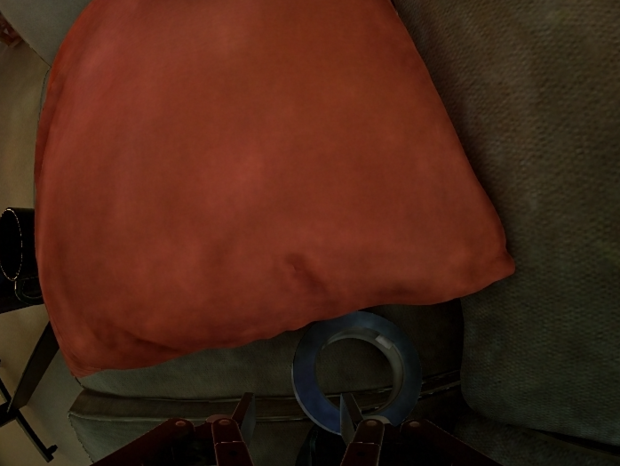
> In this image, which is closer: the blue tape roll located at <384, 333> or the orange pillow located at <260, 155>?
The orange pillow is closer to the camera.
> Could you work out the distance between the orange pillow located at <260, 155> and the blue tape roll located at <384, 333>? Round it.
roughly 7 inches
> Verify: the spot at pixel <191, 72> has smaller depth from the camera than the spot at pixel <176, 409>. Yes or no?
Yes.
